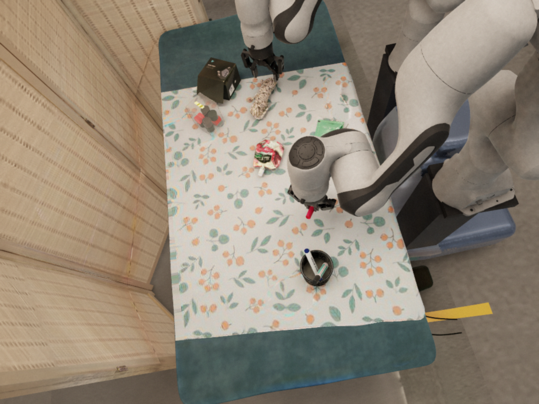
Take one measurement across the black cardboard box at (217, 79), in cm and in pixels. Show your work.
True size: about 14.7 cm
Endpoints: (200, 72), (236, 87)
Apparent size = sqrt((236 - 200)^2 + (87 - 72)^2) = 39 px
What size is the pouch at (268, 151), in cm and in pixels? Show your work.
True size: about 10.6 cm
Endpoints: (263, 170), (272, 141)
Apparent size = sqrt((272 - 263)^2 + (170 - 141)^2) = 30 px
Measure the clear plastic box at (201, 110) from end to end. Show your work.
True size: about 13.6 cm
Endpoints: (191, 100), (219, 127)
Apparent size = sqrt((219 - 191)^2 + (127 - 100)^2) = 39 px
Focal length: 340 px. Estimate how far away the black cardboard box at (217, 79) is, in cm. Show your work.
Depth = focal length * true size / apparent size = 340 * 14.7 / 39 = 128.2 cm
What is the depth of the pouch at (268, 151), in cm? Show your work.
Depth = focal length * true size / apparent size = 340 * 10.6 / 30 = 120.1 cm
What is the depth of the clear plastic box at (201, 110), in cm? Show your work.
Depth = focal length * true size / apparent size = 340 * 13.6 / 39 = 118.6 cm
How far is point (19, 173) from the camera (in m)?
0.991
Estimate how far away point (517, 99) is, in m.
0.627
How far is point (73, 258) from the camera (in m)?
1.260
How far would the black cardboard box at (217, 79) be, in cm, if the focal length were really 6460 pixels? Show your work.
Depth = focal length * true size / apparent size = 6460 * 14.7 / 39 = 2434.9 cm
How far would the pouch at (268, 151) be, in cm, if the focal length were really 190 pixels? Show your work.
Depth = focal length * true size / apparent size = 190 * 10.6 / 30 = 67.1 cm
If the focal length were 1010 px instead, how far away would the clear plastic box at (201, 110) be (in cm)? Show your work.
Depth = focal length * true size / apparent size = 1010 * 13.6 / 39 = 352.2 cm
